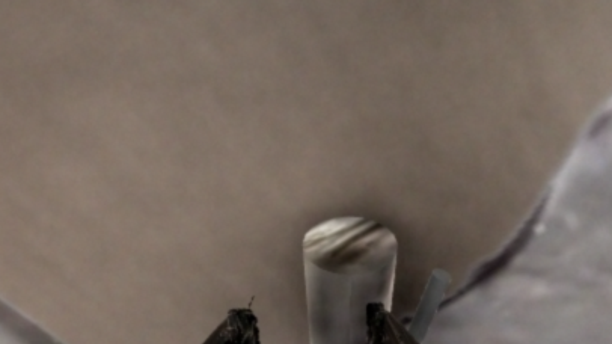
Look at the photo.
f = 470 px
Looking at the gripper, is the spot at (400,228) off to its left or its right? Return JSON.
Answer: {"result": "right"}
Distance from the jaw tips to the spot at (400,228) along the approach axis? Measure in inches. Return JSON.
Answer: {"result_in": 0.7}
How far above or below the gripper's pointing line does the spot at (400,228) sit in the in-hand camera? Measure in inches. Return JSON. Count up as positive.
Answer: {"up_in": 0.5}
